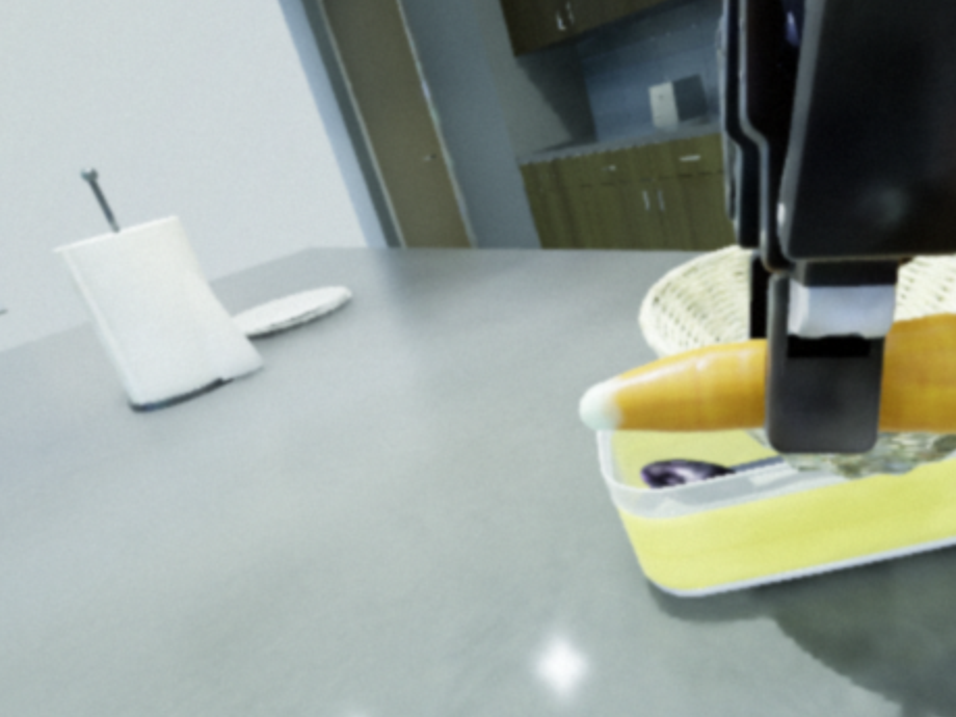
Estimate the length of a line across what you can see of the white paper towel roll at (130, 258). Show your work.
Real size ≈ 30.8 cm
Edge pixels: (83, 168), (202, 394)
Apparent size = sqrt((202 - 83)^2 + (394 - 168)^2) = 255 px
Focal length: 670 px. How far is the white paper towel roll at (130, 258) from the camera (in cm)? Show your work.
Distance = focal length * real size / apparent size = 670 * 30.8 / 255 = 80.9 cm
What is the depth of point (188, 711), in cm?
34.3
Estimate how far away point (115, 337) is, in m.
0.838
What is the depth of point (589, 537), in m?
0.395
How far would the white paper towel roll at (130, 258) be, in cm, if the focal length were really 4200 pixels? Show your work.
Distance = focal length * real size / apparent size = 4200 * 30.8 / 255 = 507.3 cm
